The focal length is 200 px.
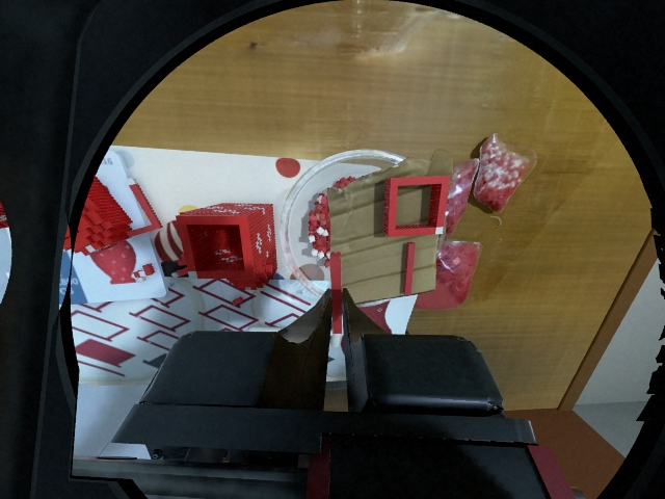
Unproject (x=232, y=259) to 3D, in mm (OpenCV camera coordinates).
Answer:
(-101, 10, 206)

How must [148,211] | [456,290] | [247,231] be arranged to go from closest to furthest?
[247,231]
[148,211]
[456,290]

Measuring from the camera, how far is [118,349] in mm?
311

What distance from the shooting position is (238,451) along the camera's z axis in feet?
0.207

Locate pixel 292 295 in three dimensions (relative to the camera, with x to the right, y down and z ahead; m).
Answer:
(-0.059, 0.068, 0.299)

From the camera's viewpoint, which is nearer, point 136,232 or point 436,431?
point 436,431

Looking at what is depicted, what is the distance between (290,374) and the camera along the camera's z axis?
4.7 centimetres

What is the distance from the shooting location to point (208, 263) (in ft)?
0.639

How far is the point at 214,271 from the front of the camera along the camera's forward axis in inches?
7.02

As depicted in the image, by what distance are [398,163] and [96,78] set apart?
21.6 centimetres

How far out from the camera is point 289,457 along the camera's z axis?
0.062 meters

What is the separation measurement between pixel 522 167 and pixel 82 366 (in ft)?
3.244

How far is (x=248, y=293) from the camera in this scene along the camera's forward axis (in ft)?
0.964

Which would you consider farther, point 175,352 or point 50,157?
point 175,352

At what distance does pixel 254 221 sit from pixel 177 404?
16.7 cm

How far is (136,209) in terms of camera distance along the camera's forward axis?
9.68 inches
